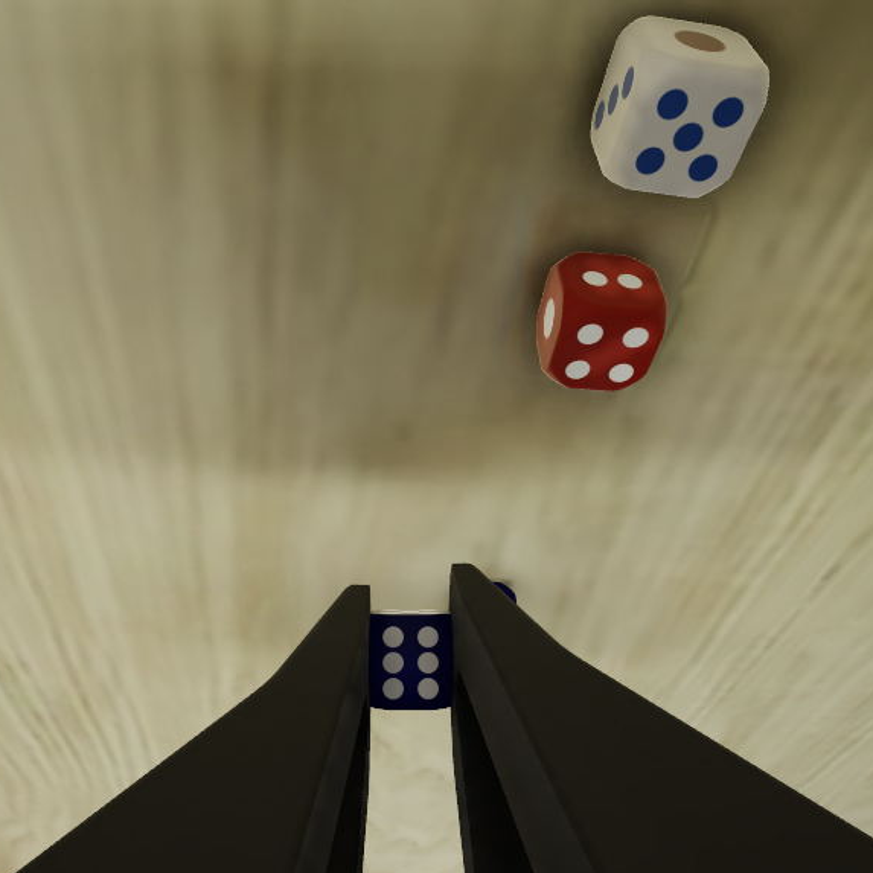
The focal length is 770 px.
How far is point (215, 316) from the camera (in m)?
0.116
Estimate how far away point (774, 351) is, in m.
0.120
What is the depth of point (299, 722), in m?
0.061
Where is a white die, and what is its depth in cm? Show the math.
Pixel: (648, 124)
Opposite edges: (602, 84), (750, 132)
Size in pixels = sqrt((750 - 602)**2 + (132 - 84)**2) = 156 px
Actual size ~ 1.7 cm
Depth = focal length * actual size / size in pixels = 770 * 1.7 / 156 = 8.4 cm
